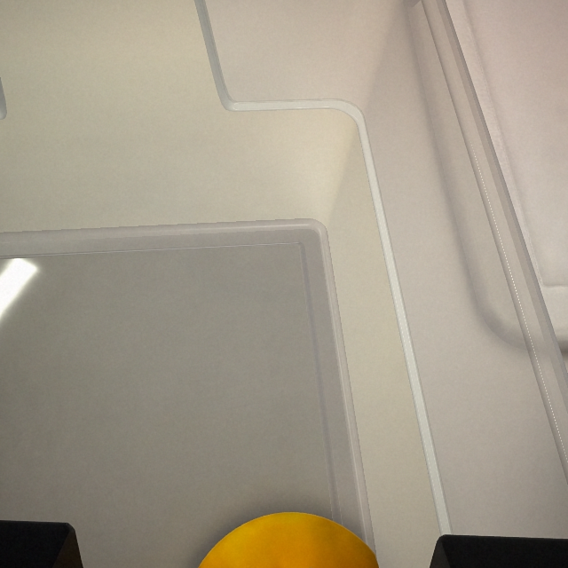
the depth at the spot at pixel (485, 22)?
350 mm
Give the 3D distance separating the spot at pixel (529, 242) and the spot at pixel (564, 277).
20 mm
Quick one: depth of the spot at pixel (529, 242)?
275 mm
What's the camera depth reading for the spot at pixel (560, 104)?
323 mm
Report the depth value at the spot at pixel (516, 81).
330 mm
